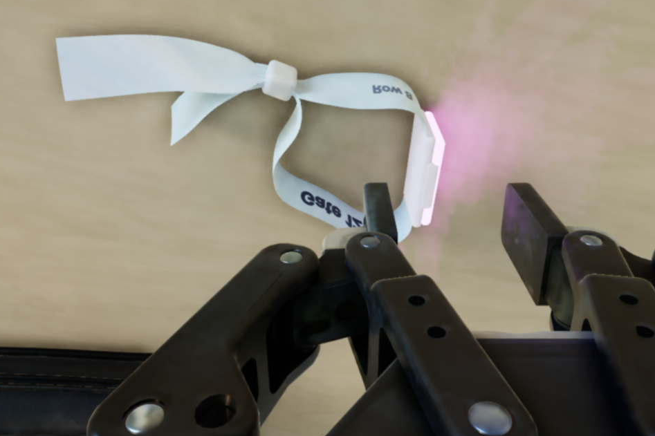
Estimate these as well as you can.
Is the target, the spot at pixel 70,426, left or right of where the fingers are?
In this image, the spot at pixel 70,426 sits on the gripper's left.
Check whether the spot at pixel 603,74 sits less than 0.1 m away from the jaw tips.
Yes
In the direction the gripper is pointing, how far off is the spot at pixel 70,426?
For the fingertips to be even with the spot at pixel 70,426, the arm must advance 2.7 cm.
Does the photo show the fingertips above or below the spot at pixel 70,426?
In the photo, the fingertips are above the spot at pixel 70,426.
